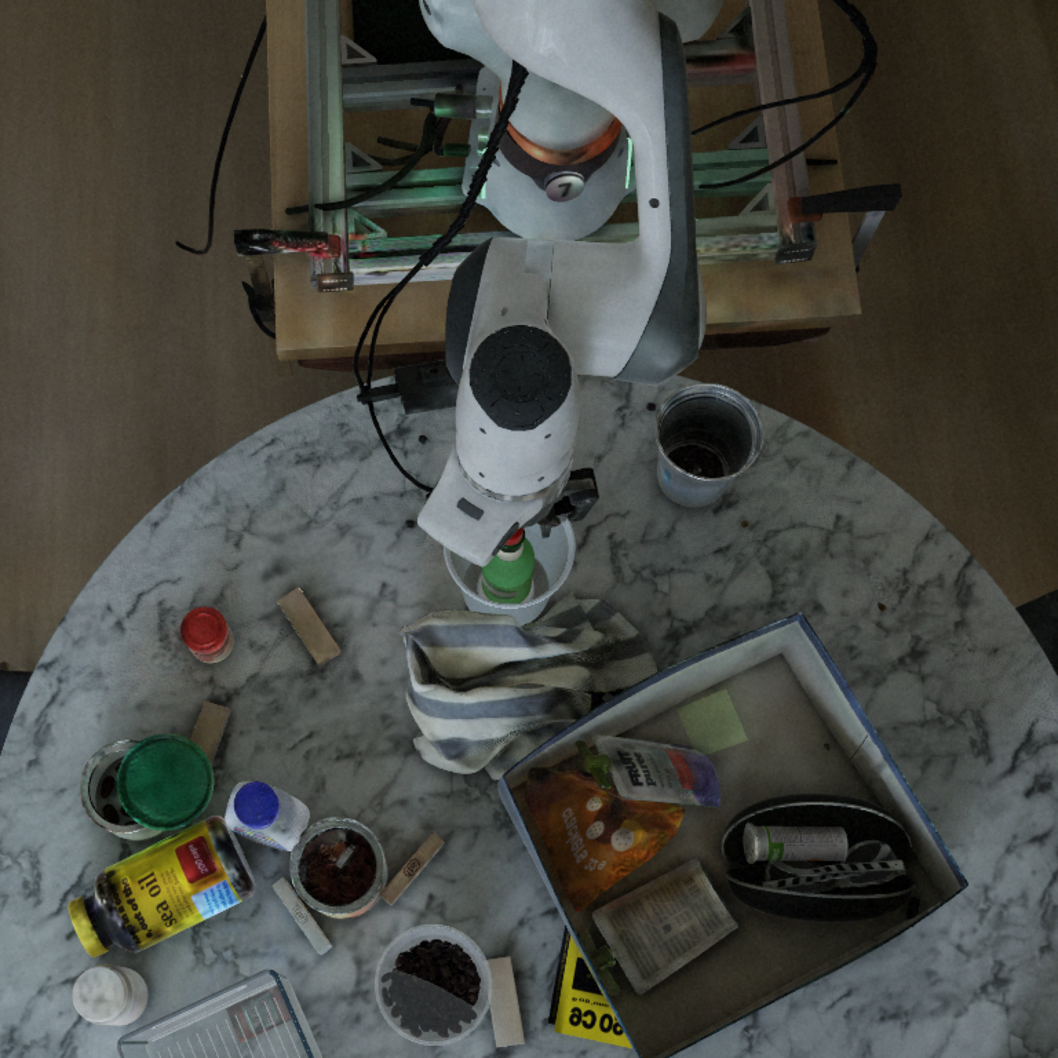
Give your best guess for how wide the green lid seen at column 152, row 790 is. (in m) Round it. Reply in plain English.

The span of the green lid seen at column 152, row 790 from edge to edge is 0.1 metres.

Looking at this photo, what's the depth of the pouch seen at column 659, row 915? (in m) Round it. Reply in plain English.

The pouch seen at column 659, row 915 appears at a camera distance of 1.5 metres.

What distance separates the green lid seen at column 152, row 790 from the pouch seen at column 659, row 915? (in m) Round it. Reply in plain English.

The green lid seen at column 152, row 790 and the pouch seen at column 659, row 915 are 0.5 metres apart.

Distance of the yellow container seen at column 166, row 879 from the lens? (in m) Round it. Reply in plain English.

The range from the camera to the yellow container seen at column 166, row 879 is 1.4 metres.

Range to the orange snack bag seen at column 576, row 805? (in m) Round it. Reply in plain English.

The range from the camera to the orange snack bag seen at column 576, row 805 is 1.5 metres.

